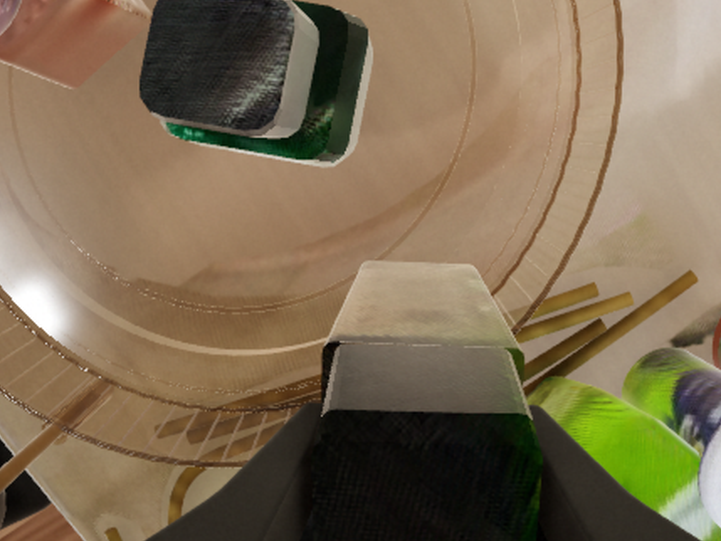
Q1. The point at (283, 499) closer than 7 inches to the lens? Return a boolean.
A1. true

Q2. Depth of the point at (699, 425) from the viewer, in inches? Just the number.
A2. 8.4

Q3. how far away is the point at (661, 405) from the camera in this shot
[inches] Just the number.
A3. 9.6

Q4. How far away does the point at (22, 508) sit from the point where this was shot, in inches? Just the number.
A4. 19.6

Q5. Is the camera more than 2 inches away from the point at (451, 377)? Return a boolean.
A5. true

